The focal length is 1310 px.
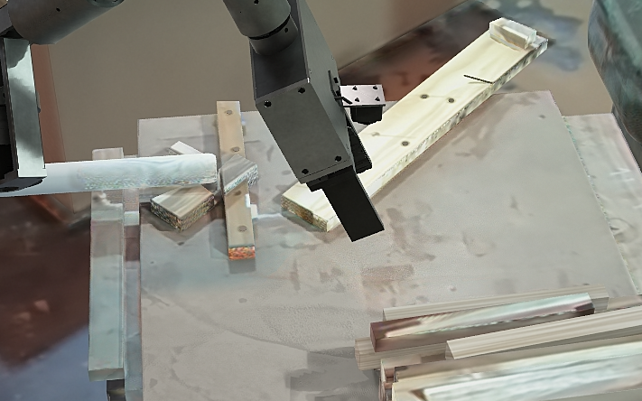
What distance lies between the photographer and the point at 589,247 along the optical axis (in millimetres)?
1323

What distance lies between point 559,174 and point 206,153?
1.247 ft

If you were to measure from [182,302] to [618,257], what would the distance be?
43.7 cm

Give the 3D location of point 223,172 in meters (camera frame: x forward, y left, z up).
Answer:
(1.379, 0.103, 0.030)

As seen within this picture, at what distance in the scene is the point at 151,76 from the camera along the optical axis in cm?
245.1

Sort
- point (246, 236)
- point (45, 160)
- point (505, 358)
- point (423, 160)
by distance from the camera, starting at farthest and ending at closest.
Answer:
1. point (45, 160)
2. point (423, 160)
3. point (246, 236)
4. point (505, 358)

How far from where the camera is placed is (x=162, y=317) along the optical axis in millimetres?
1251

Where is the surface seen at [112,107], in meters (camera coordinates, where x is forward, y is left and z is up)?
(2.420, 0.386, 0.171)

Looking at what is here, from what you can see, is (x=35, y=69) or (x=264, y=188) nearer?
(x=264, y=188)

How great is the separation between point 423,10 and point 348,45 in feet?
0.783

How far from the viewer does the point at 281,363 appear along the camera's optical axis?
1.205m

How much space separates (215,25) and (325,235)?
1.242 meters

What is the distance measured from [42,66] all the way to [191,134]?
0.909 m

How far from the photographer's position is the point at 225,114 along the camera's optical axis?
1468 millimetres

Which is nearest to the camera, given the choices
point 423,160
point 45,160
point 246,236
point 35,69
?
point 246,236

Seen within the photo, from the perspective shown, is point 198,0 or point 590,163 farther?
point 198,0

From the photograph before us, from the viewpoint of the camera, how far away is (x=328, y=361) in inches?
47.51

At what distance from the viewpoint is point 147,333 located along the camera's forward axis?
123.4 cm

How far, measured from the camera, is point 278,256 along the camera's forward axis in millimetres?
1314

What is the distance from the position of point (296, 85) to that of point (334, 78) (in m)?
0.097

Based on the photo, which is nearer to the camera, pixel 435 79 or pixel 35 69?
pixel 435 79

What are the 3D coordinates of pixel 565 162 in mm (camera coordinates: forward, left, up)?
(1429, -267, 42)

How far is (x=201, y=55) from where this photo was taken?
2.520m
